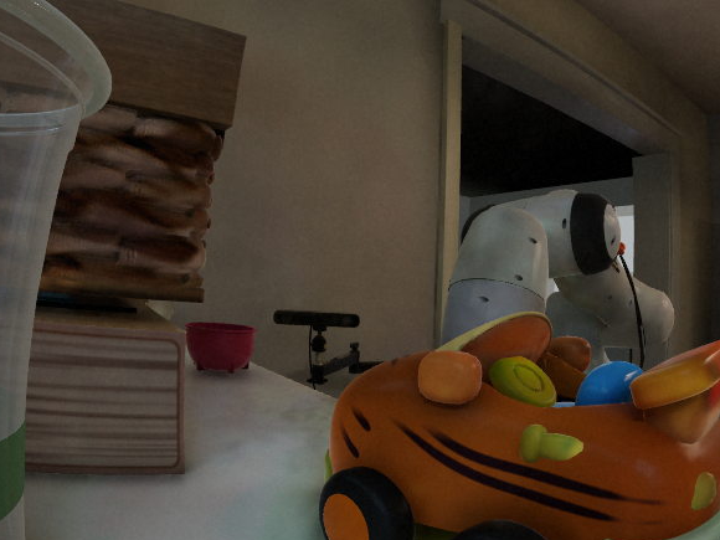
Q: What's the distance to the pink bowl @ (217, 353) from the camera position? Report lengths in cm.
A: 37.3
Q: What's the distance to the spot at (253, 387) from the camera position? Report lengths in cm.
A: 34.8
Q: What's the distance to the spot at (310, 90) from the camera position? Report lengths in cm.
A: 125.1
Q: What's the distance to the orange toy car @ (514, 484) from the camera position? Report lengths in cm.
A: 10.2
